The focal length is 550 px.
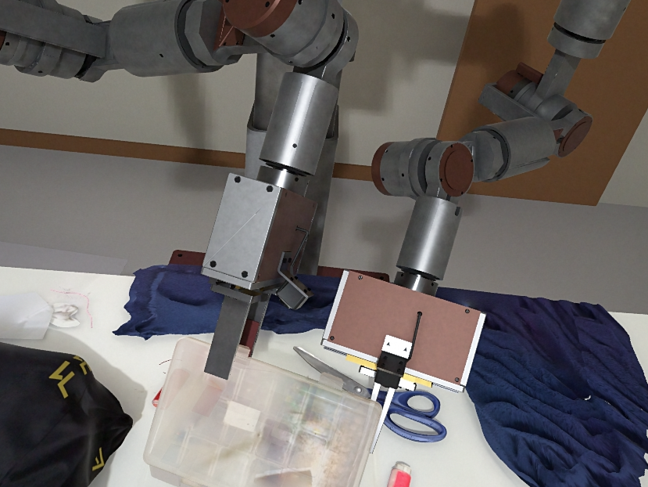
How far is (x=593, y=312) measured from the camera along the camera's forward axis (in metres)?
0.811

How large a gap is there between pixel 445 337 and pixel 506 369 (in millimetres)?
169

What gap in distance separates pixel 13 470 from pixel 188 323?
0.270 m

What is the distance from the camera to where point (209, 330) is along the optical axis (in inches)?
27.42

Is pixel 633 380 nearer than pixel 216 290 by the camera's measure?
No

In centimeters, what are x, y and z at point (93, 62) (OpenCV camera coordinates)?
(-26.2, -20.6, 63.1)

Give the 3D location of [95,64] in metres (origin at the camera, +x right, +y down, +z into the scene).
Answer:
(-0.256, -0.201, 0.624)

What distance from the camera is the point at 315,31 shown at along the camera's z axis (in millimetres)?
438

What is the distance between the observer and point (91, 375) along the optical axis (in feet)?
1.853

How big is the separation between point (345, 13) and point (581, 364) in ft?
1.706

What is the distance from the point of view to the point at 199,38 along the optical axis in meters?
0.497

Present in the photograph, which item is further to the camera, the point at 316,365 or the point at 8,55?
the point at 316,365

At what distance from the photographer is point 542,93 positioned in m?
0.802

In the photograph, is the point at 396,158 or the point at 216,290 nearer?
the point at 216,290

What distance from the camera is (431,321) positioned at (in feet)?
1.833

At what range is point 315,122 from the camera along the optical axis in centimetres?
47.5

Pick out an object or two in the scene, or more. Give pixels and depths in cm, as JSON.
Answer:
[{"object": "translucent plastic organizer box", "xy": [260, 450], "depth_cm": 51.2}, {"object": "crumpled white tissue", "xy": [59, 319], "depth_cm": 68.5}, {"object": "navy blue cloth", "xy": [582, 340], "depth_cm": 73.9}, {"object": "blue handled scissors", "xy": [397, 408], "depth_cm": 63.7}]

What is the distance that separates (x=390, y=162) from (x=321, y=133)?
164mm
